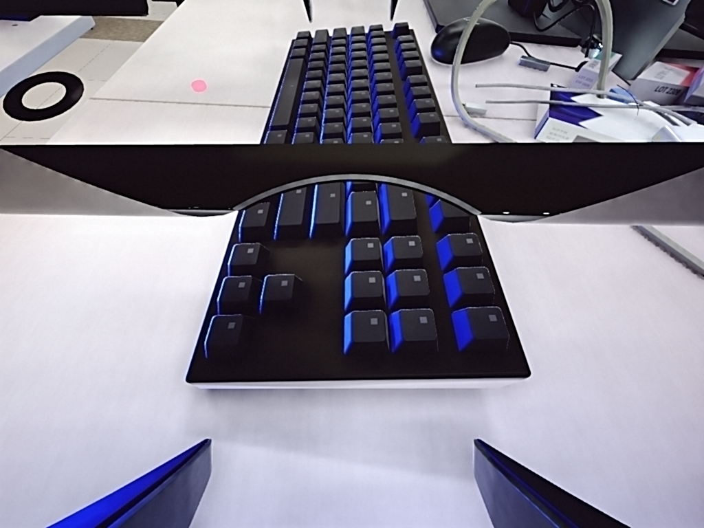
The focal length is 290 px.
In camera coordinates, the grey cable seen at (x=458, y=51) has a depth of ten inches.
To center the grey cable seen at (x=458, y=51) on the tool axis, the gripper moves four inches to the right and ten inches up.
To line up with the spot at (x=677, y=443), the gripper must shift right.
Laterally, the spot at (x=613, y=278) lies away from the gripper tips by seven inches to the right.
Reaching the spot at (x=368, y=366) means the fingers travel zero inches to the right, one inch up and one inch forward.
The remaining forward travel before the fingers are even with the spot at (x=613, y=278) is three inches.
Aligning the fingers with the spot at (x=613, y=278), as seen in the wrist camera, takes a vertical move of two inches up.
